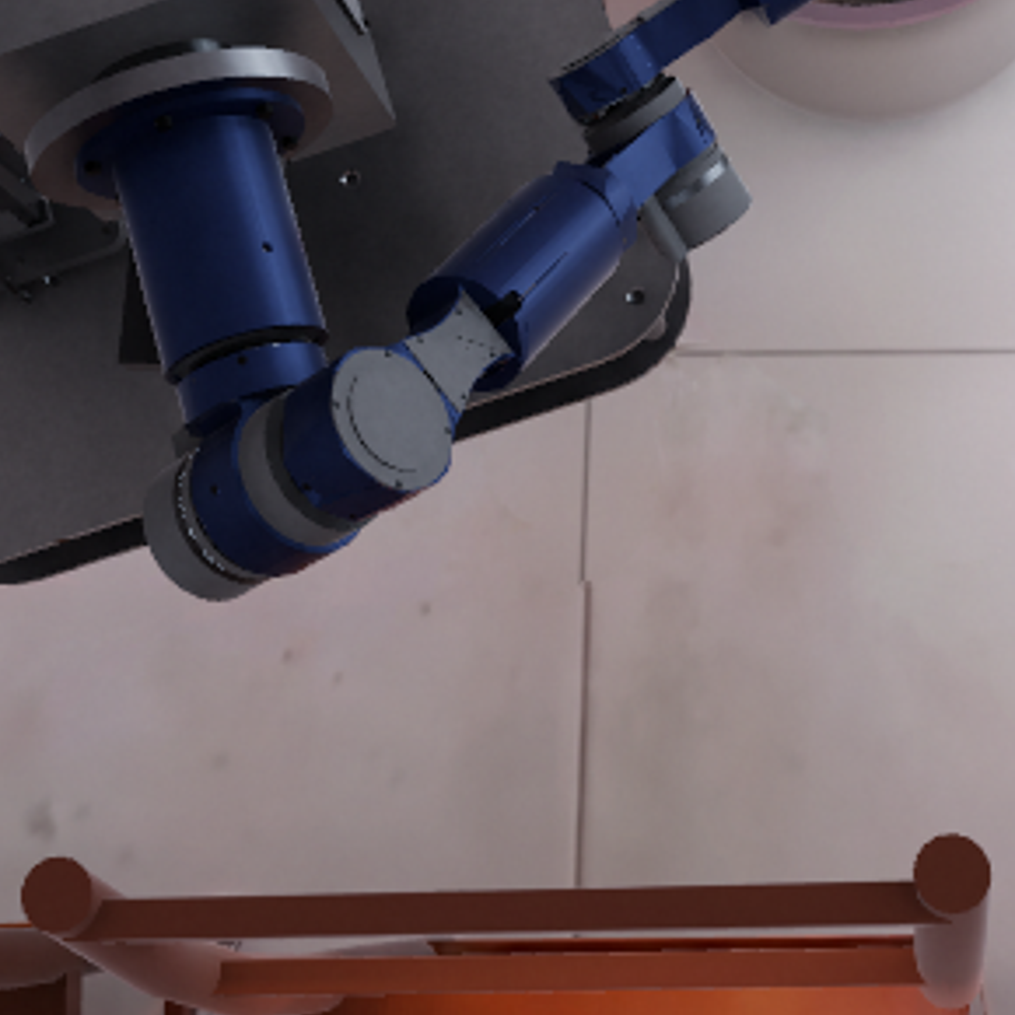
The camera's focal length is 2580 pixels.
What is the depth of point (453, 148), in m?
1.690
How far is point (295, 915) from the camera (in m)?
1.094
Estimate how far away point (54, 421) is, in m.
1.673
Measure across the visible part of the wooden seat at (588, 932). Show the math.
Actual size ≈ 40.0 cm
Edge pixels: (42, 932), (986, 932)
Size in the image = 986 - 42 = 944 px
